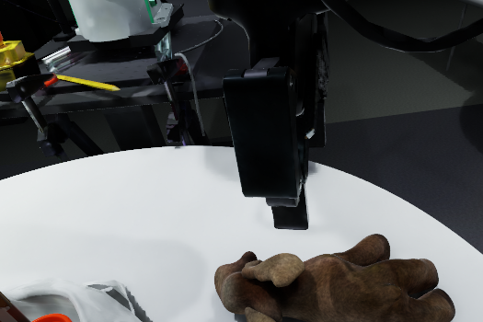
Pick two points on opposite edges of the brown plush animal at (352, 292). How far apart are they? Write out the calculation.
Real size ~ 19.9 cm
Edge pixels: (226, 309), (438, 281)
Apparent size = sqrt((438 - 226)**2 + (309 - 281)**2) = 214 px
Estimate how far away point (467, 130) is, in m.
1.898
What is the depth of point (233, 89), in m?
0.146
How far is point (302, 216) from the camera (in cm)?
21.6
